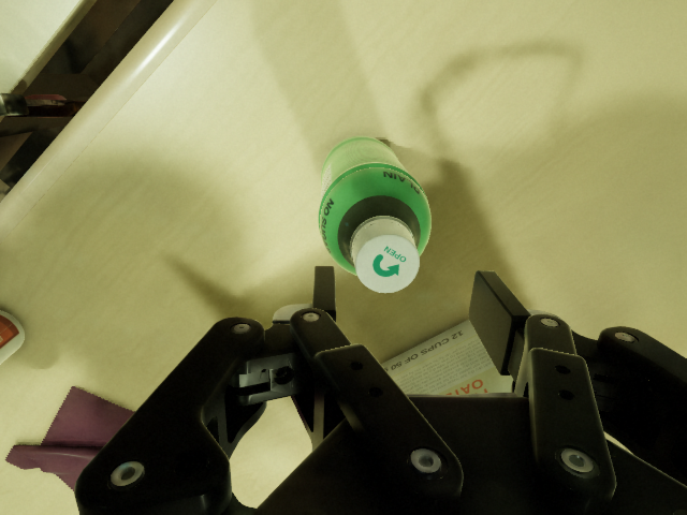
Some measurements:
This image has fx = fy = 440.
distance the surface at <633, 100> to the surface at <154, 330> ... 19.5 inches
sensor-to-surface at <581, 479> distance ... 2.7 inches
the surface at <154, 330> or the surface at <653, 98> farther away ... The surface at <154, 330>
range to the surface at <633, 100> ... 14.7 inches
